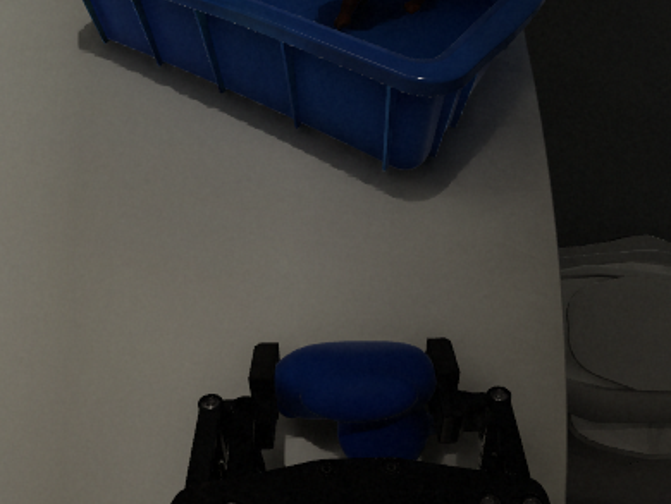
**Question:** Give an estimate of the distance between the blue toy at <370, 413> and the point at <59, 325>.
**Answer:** 144 millimeters

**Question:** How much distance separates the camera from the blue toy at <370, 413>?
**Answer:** 144 millimeters

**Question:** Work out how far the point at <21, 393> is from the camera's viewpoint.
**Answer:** 195 millimeters

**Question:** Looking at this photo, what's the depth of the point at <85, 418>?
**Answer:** 191 millimeters

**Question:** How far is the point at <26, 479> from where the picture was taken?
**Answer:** 178 millimeters

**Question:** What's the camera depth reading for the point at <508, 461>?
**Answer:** 128 millimeters

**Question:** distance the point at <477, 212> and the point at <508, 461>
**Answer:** 130 millimeters

